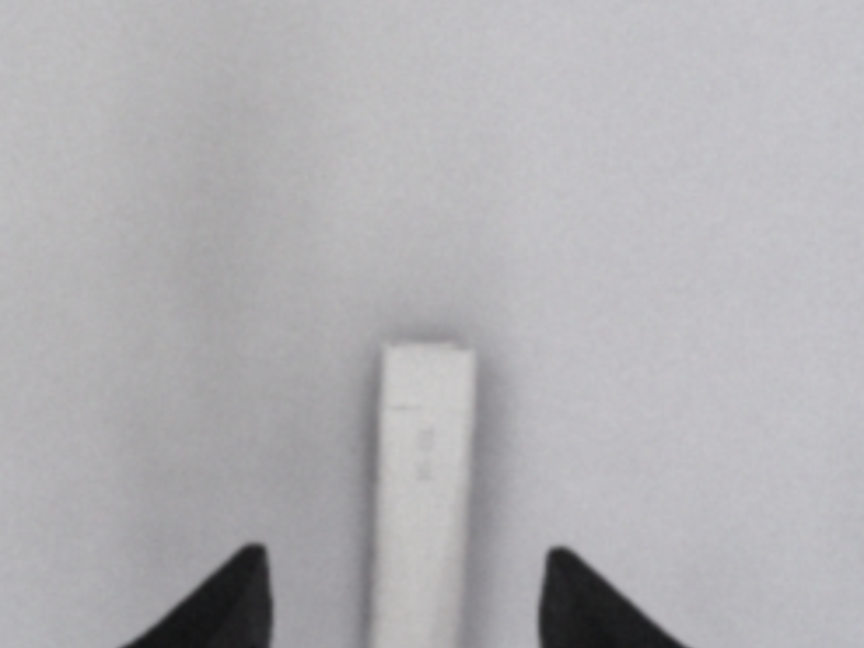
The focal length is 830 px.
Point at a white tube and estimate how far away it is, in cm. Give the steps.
Pixel: (414, 422)
Edge pixels: (417, 636), (429, 343)
Span in pixels = sqrt((429 - 417)^2 + (636 - 343)^2) = 293 px
Actual span ≈ 6.2 cm
Depth = focal length * actual span / span in pixels = 830 * 6.2 / 293 = 17.6 cm
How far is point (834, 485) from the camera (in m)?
0.186
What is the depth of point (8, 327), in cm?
18.9
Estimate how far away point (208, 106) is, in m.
0.181
